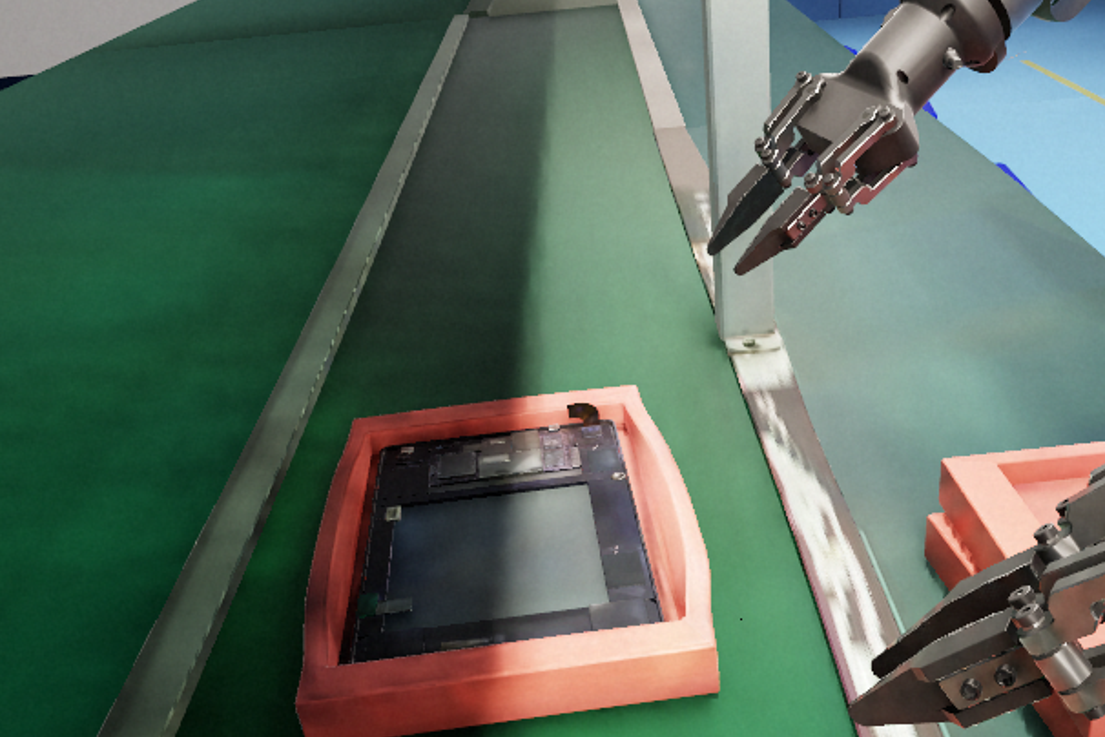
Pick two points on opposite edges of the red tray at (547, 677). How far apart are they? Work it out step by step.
True span: about 22.6 cm
Opposite edges: (308, 586), (700, 533)
Span in the image = sqrt((700 - 308)^2 + (586 - 533)^2) = 396 px
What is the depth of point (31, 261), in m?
1.37
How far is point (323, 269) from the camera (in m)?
1.25
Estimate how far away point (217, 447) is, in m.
0.89
